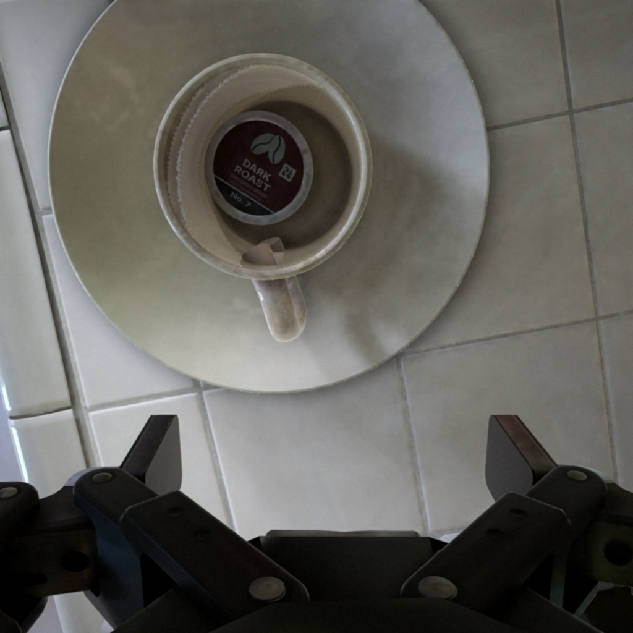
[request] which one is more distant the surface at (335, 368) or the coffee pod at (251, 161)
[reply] The surface at (335, 368), by depth.
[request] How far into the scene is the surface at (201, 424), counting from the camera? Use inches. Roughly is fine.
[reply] It's about 15 inches away.
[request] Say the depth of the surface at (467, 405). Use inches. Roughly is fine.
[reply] The camera is 15 inches from the surface at (467, 405).
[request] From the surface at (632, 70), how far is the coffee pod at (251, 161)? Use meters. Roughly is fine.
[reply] Roughly 0.21 meters in a straight line.
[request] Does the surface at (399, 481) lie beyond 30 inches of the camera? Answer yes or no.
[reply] No
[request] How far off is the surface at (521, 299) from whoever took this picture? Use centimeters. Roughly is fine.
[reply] It's roughly 37 centimeters from the lens.
